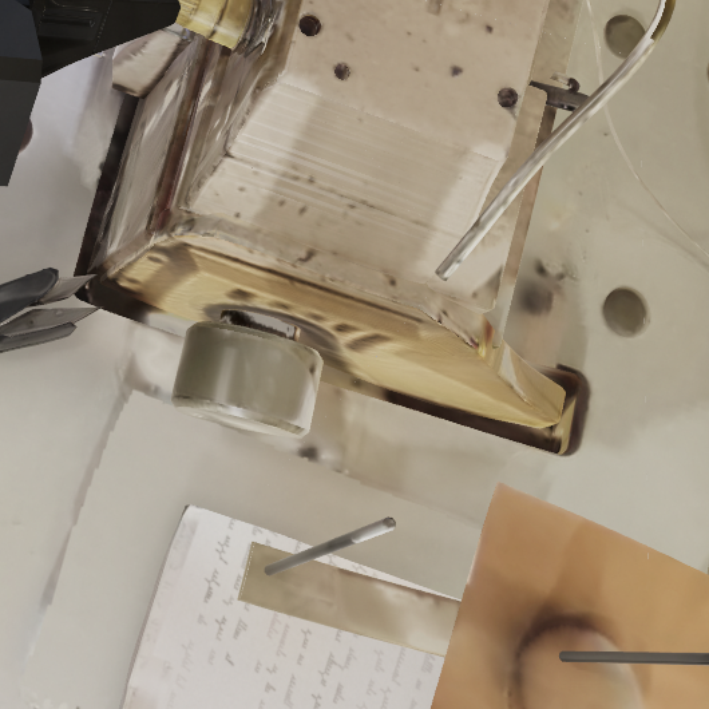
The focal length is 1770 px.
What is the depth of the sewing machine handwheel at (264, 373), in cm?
79.1
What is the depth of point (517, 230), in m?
0.817
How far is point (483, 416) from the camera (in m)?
0.909
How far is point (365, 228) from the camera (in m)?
0.741
